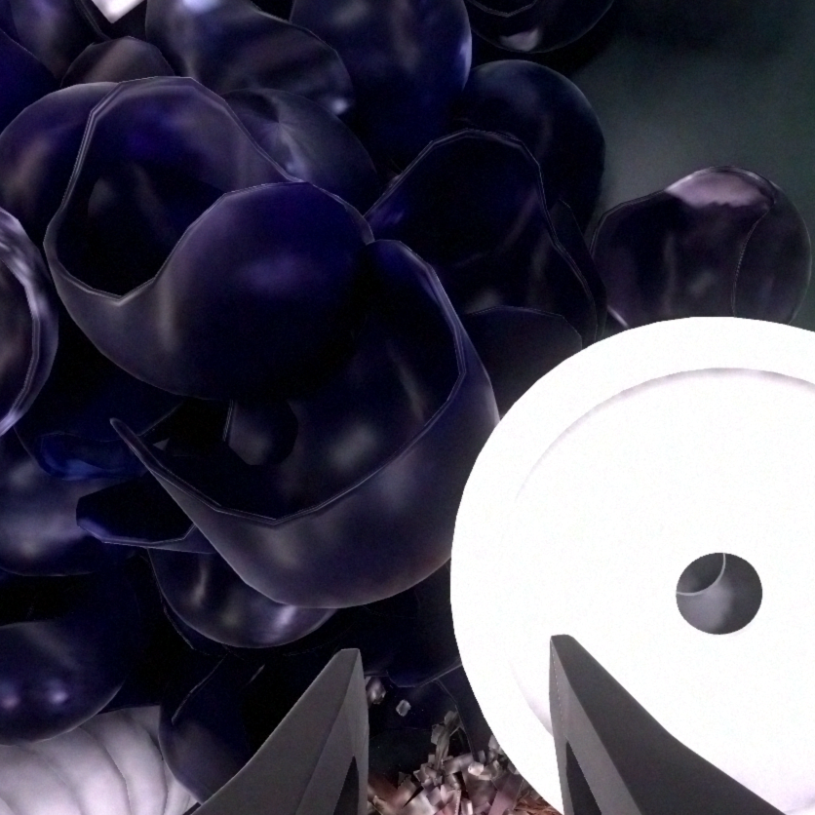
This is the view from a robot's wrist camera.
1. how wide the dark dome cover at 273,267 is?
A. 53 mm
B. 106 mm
B.
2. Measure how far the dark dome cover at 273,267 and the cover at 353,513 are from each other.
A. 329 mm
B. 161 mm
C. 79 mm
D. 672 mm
C.
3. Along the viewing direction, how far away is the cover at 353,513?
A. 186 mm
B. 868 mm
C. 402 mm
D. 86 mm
A.
